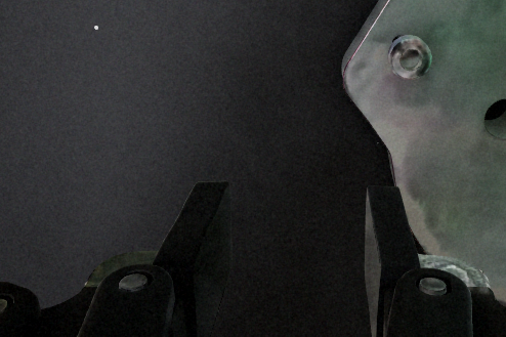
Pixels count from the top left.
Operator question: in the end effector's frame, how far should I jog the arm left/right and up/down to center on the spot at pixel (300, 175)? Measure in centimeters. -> To line the gripper up with the spot at pixel (300, 175) in its own frame, it should move 0.3 cm to the left and 3.1 cm down.
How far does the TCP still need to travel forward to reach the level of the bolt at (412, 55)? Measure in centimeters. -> Something like 5.6 cm.
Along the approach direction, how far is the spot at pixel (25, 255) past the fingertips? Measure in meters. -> Around 0.098 m forward.
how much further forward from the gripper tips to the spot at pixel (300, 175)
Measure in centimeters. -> The spot at pixel (300, 175): 9.6 cm.
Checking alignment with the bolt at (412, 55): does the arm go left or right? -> Right.
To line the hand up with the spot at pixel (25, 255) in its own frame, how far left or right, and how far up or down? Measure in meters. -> Shift 0.126 m to the left and 0.070 m down.
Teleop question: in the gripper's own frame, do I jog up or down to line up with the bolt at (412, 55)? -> The gripper should go up.
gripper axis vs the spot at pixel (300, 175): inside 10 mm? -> No
